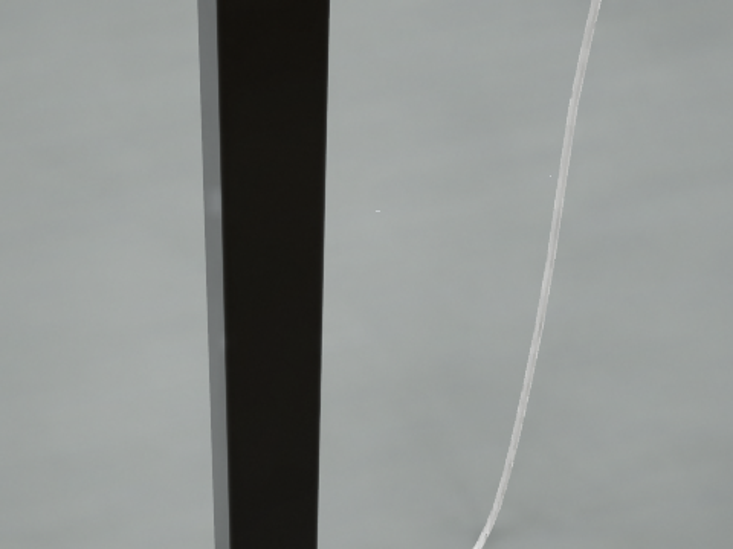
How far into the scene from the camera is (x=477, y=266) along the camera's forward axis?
55.57 inches

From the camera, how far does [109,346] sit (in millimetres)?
1378

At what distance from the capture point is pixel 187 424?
4.439 ft

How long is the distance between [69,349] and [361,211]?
0.160 meters

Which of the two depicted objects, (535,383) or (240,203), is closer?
(240,203)

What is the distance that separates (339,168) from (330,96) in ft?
0.151

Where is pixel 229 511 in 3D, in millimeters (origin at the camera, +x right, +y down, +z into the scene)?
(-39, 67, 837)

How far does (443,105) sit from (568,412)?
19.1cm

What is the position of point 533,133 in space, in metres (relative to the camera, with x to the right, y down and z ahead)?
(0.083, -0.070, 1.461)

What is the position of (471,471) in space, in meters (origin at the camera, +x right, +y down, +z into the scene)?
(0.048, 0.090, 1.342)

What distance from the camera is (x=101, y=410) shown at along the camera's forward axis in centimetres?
135.6

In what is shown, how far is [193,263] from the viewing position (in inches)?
55.44

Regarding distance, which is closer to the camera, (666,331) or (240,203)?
(240,203)

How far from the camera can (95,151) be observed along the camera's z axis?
144.7 cm

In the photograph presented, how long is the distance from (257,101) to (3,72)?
801 mm

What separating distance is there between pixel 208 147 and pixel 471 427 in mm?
643

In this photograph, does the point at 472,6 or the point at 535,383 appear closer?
the point at 535,383

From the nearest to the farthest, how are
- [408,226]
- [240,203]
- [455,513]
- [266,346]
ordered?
[240,203] → [266,346] → [455,513] → [408,226]

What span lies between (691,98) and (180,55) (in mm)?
257

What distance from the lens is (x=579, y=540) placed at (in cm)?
132.2

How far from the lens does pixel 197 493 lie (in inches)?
52.41

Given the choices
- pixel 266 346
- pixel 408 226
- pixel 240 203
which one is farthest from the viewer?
pixel 408 226

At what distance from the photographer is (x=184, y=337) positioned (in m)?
1.382
